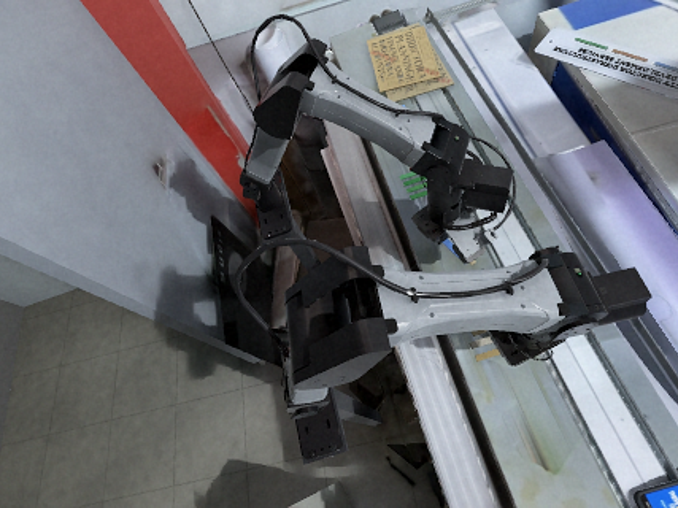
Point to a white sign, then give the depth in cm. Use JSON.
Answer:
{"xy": [642, 70], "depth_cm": 90.4}

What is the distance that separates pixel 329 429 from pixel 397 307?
17.56 inches

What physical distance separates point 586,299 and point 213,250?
4.510 ft

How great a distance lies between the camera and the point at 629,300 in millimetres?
389

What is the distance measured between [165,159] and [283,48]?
20.94 inches

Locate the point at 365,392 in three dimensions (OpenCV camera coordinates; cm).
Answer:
(11.4, 58.3, 156.1)

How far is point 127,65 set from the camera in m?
1.13

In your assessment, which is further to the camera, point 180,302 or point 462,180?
point 180,302

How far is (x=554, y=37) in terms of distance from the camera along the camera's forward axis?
3.326 ft

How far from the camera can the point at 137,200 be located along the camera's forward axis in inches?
43.53

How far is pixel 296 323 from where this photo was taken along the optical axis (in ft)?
1.14

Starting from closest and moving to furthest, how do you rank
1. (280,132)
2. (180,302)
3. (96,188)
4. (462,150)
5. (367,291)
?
1. (367,291)
2. (462,150)
3. (280,132)
4. (96,188)
5. (180,302)

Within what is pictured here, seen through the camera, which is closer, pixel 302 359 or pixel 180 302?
pixel 302 359

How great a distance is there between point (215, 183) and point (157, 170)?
34.6cm

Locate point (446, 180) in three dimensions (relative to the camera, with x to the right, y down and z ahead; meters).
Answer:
(0.154, -0.105, 0.528)

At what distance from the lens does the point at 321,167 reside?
1633mm

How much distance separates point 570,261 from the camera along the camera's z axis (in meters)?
0.37

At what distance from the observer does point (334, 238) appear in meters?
1.79
